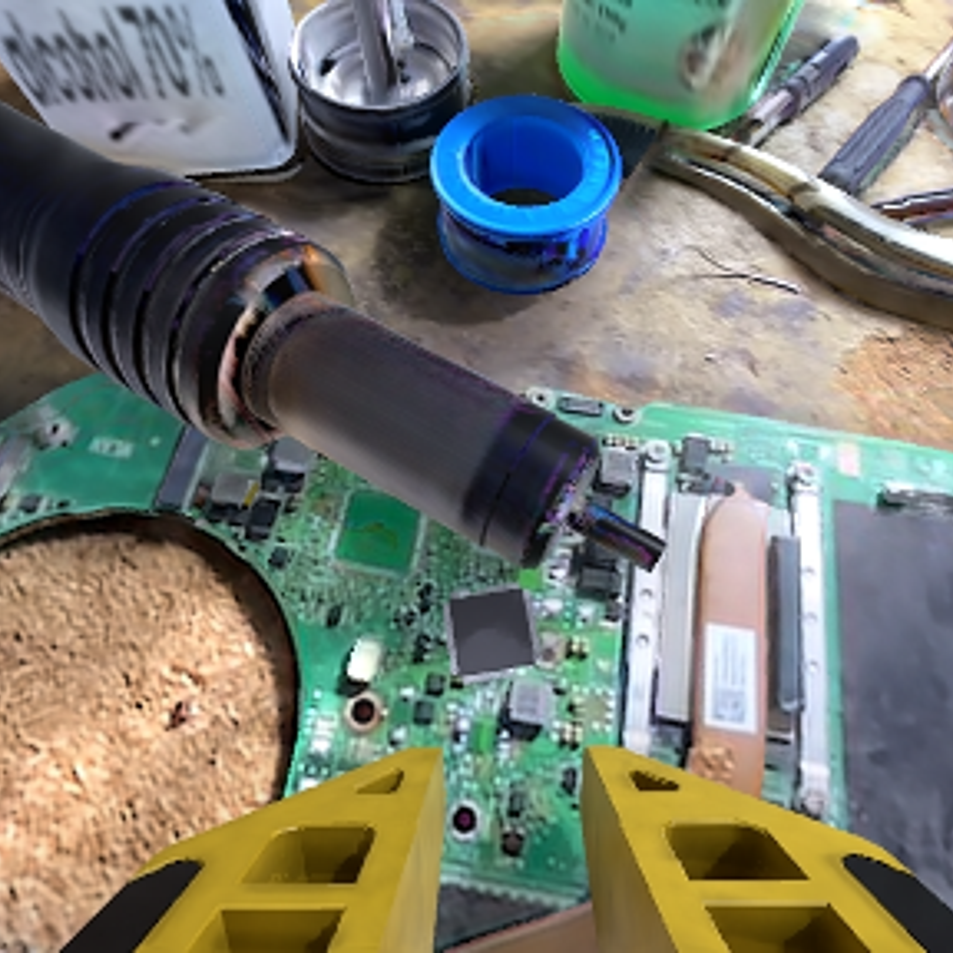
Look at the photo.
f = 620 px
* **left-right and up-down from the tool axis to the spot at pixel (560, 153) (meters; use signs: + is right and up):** [0.012, 0.091]
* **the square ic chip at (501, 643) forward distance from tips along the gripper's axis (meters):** 0.020
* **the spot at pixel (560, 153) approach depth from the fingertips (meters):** 0.088
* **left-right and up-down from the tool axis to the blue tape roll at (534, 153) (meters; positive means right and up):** [0.007, 0.092]
